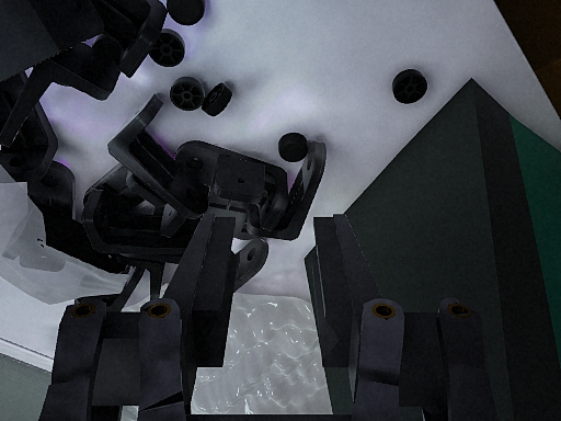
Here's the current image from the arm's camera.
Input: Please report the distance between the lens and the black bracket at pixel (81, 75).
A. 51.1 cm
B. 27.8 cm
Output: B.
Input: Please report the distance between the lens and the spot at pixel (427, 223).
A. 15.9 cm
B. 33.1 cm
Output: B.
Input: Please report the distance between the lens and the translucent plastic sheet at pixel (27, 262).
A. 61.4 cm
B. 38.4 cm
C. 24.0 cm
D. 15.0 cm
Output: B.
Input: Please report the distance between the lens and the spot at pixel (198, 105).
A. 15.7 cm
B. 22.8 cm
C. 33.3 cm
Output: C.
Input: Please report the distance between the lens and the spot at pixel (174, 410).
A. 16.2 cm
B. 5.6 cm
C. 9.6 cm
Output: C.
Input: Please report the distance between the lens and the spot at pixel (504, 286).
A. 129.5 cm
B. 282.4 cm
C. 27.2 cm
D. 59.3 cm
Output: C.
